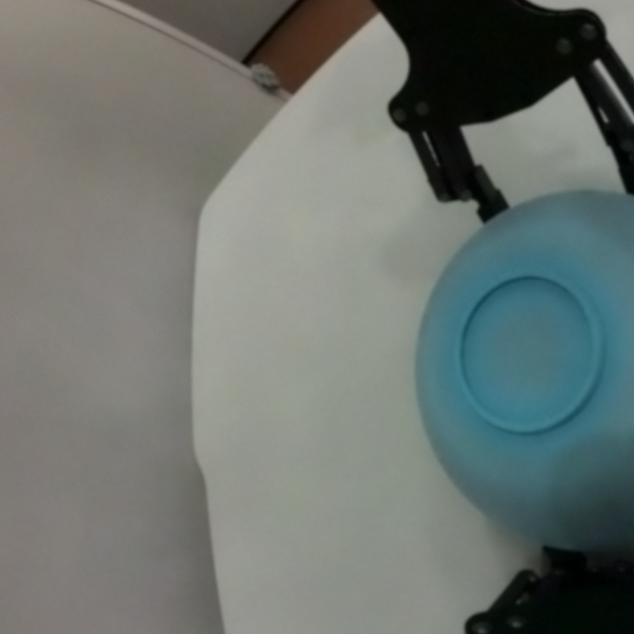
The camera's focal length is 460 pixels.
[request] Can you tell how far the surface at column 200, row 551 is from the camera?
[reply] 40.6 centimetres.
[request] Let me know the depth of the surface at column 347, row 363.
[reply] 31.2 centimetres.
[request] Taking 14 centimetres as the threshold, is the blue bowl located at column 606, row 360 beyond it from the camera?
[reply] No.
[request] Which is farther out, the surface at column 55, row 416 or the surface at column 80, row 20?
[reply] The surface at column 80, row 20.
[request] What depth would a depth sensor at the camera report for the surface at column 484, row 212?
[reply] 18.9 centimetres.
[request] In terms of depth, which comes first from the camera: the surface at column 434, row 446 or the surface at column 10, row 191?
[reply] The surface at column 434, row 446.
[request] What's the length of the vector from the surface at column 484, row 212 to the blue bowl located at column 606, row 360?
[reply] 10.3 centimetres.
